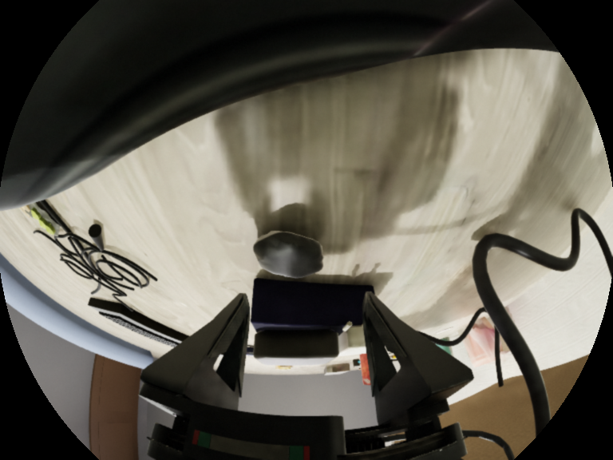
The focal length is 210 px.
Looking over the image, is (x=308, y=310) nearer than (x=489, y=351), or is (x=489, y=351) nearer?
(x=308, y=310)

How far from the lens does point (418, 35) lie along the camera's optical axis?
0.114 feet

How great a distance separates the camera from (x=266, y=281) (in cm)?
19.5

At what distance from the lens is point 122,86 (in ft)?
0.080

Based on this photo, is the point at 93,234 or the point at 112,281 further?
the point at 112,281

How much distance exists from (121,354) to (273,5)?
69.01 inches

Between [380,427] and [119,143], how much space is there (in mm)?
162

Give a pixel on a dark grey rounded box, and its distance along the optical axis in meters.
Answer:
[321, 348], 0.172 meters

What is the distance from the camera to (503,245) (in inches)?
6.04

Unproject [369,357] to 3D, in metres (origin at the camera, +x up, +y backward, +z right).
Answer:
(-0.073, -0.104, 0.037)

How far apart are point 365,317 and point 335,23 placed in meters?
0.133

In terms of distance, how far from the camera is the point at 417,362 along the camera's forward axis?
61 mm

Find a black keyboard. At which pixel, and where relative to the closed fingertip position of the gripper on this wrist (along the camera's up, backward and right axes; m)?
(145, 323), offset (-0.149, -0.202, -0.337)

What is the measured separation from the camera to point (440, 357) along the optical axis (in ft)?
0.198

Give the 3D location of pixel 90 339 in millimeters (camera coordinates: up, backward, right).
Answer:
(-637, -659, -1262)

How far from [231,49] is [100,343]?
1.605 metres

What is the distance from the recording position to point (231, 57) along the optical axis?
34 millimetres

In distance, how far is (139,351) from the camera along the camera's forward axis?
1067 mm

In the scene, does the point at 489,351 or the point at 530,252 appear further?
the point at 489,351
